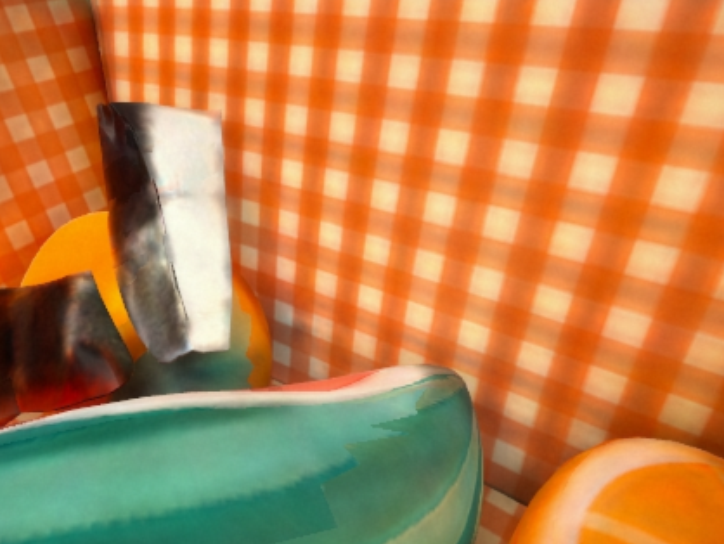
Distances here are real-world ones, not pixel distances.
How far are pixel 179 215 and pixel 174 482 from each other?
1.81 inches

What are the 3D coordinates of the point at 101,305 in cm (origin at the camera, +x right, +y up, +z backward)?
(-4.1, -0.5, -7.7)

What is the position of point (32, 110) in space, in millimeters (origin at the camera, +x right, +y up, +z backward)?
(-76, 37, -112)

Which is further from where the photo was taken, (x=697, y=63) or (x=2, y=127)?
(x=2, y=127)

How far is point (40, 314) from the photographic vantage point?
7.5cm

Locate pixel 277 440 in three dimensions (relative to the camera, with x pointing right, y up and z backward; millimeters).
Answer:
(-10, -19, -59)

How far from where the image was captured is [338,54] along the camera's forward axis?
9.6 cm

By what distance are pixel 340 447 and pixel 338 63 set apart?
0.067 metres

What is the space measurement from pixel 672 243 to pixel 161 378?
0.083 meters

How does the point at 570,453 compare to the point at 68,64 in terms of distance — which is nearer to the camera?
the point at 570,453

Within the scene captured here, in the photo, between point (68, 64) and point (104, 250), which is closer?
point (104, 250)

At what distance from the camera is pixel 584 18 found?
0.077m

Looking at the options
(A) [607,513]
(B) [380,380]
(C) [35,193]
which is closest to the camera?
(A) [607,513]

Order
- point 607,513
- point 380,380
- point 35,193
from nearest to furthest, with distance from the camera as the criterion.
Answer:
point 607,513 → point 380,380 → point 35,193

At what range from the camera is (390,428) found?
7.0cm

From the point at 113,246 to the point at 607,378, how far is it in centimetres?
8.5

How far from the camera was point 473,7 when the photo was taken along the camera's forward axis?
8.3 centimetres

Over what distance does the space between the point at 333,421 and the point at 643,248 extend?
51 millimetres

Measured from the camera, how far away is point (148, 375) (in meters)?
0.092

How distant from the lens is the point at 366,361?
113 millimetres

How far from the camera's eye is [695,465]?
71mm

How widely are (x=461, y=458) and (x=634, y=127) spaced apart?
52 millimetres

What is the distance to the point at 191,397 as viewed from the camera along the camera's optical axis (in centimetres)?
6.3
